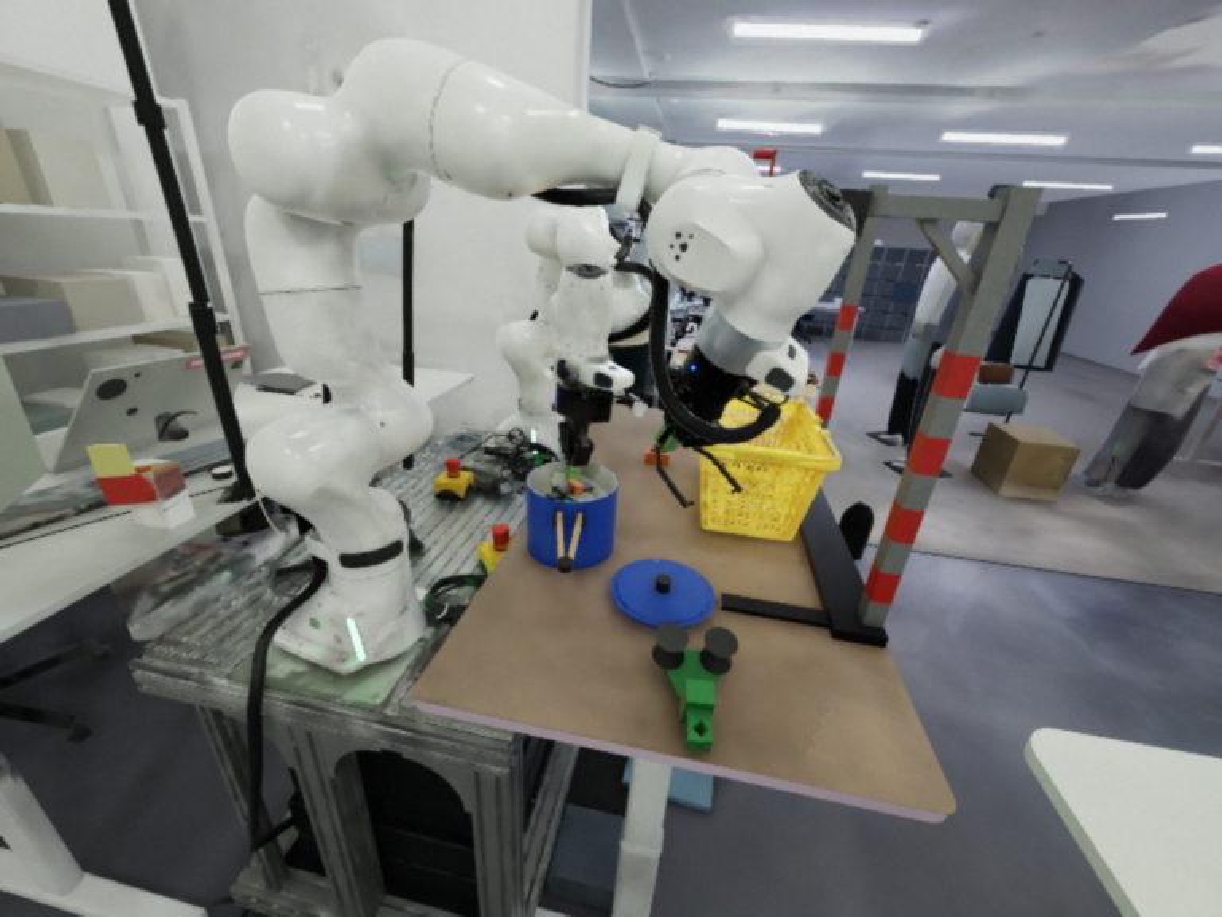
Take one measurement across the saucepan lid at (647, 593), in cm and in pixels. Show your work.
Real span ≈ 16.1 cm
Endpoints: (611, 593), (714, 593)
Span in the image = 714 - 611 = 103 px
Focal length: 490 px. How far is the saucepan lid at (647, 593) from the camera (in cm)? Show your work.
Depth = focal length × real span / span in the image = 490 × 16.1 / 103 = 76.6 cm
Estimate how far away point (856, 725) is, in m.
0.582
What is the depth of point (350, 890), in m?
0.905
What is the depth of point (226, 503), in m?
0.966
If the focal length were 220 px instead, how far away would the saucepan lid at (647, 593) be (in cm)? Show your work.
Depth = focal length × real span / span in the image = 220 × 16.1 / 103 = 34.4 cm
